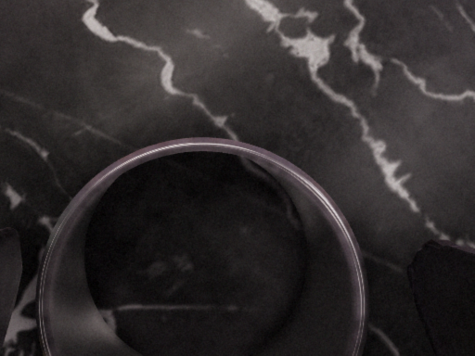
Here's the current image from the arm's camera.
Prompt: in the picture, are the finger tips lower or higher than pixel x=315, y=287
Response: Higher

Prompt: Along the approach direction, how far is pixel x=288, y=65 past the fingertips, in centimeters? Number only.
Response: 4.1

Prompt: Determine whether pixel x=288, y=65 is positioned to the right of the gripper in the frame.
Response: Yes

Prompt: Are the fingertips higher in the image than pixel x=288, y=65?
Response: No

